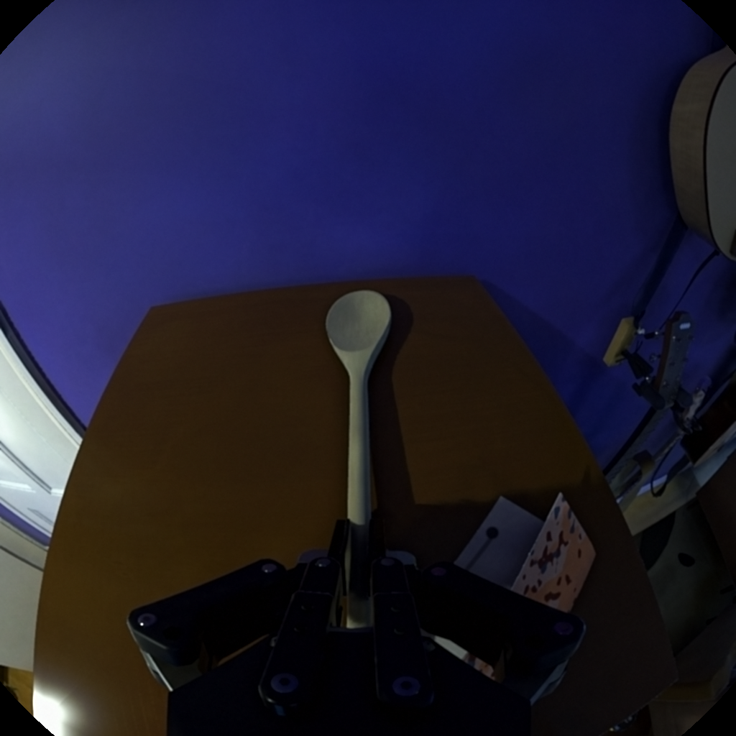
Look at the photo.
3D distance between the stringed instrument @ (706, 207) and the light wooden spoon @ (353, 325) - 17 in
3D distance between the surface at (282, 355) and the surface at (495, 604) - 9 in
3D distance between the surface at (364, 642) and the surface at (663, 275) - 21 in
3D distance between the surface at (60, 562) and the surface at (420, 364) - 11 in
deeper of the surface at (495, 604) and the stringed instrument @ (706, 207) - the stringed instrument @ (706, 207)
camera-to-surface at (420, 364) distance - 10 in
